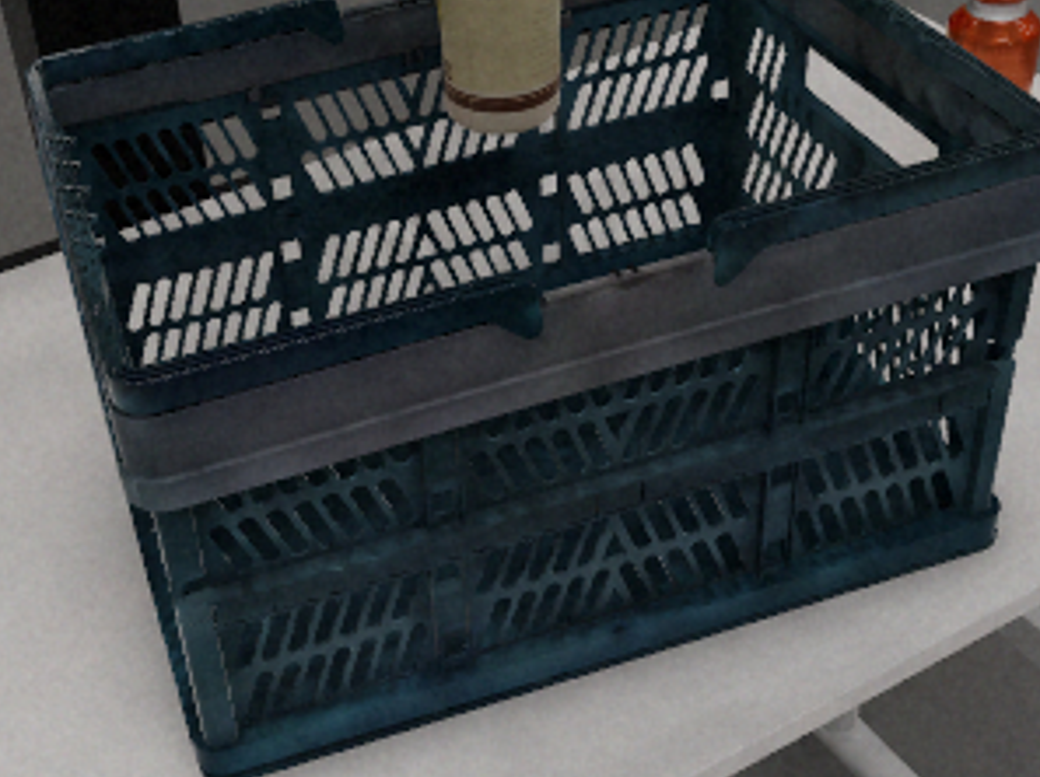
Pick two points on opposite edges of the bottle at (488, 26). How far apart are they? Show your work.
Real size ≈ 5.8 cm
Edge pixels: (442, 26), (560, 26)
Size in the image = 560 - 442 = 118 px
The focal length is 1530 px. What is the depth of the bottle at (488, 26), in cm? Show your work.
Depth = focal length * real size / size in the image = 1530 * 5.8 / 118 = 75.2 cm
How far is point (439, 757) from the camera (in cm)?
73.5
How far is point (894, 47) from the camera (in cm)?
78.3
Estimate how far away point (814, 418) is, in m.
0.727
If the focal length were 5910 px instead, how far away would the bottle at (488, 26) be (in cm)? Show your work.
Depth = focal length * real size / size in the image = 5910 * 5.8 / 118 = 290.5 cm
